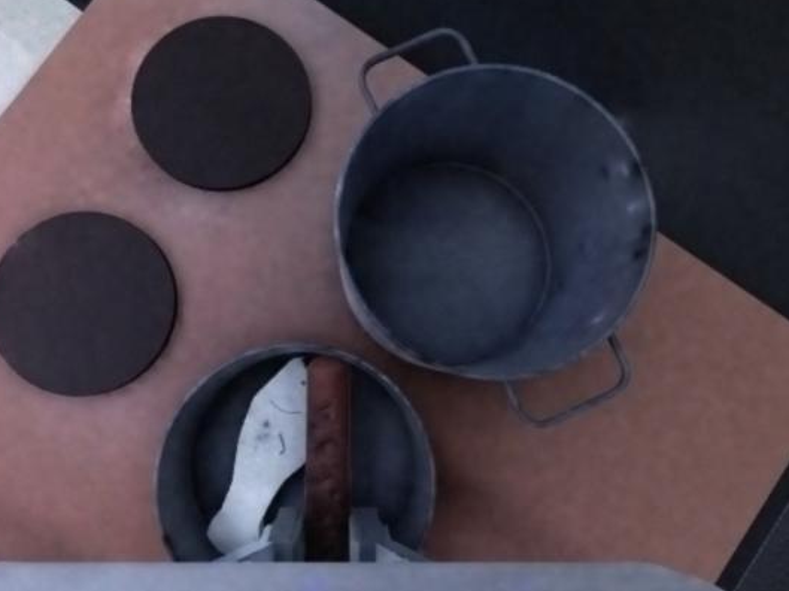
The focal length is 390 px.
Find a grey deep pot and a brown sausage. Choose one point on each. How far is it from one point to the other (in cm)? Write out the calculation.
Grey deep pot: at (543, 190), depth ≈ 19.3 cm
Brown sausage: at (319, 488), depth ≈ 15.7 cm
Gap across the image ≈ 17.4 cm
Depth gap = 19.3 − 15.7 = 3.6 cm
Total distance = √(gap across the image² + depth gap²) = √(17.4² + 3.6²) = 17.8 cm
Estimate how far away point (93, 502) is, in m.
0.204
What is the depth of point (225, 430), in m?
0.200
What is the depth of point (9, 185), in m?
0.214
